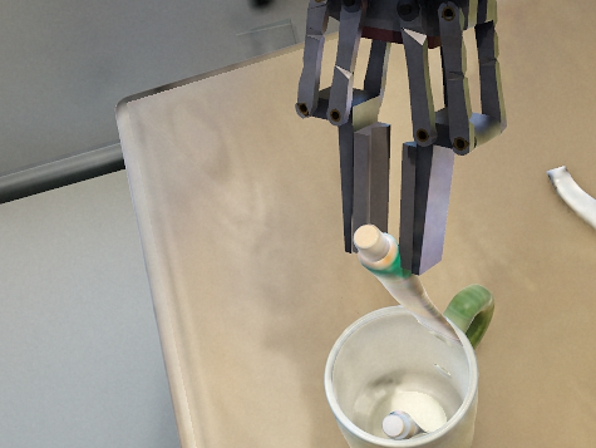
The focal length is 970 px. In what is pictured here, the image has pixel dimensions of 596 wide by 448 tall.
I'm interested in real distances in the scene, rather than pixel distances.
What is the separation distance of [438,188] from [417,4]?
8.6 centimetres

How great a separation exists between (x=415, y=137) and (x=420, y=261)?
6.1 centimetres

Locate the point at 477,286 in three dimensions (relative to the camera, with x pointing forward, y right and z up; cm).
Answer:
(59.5, 11.0, -3.9)

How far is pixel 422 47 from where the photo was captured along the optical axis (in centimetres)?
39.7

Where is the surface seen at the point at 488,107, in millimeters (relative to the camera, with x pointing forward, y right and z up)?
(419, 82, 50)

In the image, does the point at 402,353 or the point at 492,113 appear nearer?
the point at 492,113

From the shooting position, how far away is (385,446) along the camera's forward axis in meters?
0.54

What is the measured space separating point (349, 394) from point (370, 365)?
0.02 meters

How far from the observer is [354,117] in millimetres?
440

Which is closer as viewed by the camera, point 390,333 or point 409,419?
point 409,419

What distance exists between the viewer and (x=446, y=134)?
410 mm

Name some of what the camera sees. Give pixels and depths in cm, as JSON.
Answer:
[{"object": "white wrapped straw", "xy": [572, 196], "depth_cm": 69.7}]

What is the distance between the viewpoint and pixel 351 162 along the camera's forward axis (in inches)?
17.64

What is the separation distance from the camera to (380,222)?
0.47 m

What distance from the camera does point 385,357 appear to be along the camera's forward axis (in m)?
0.62

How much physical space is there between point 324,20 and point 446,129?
7.3cm

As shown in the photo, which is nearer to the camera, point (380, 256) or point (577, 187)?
point (380, 256)

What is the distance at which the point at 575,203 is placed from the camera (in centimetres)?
69.4
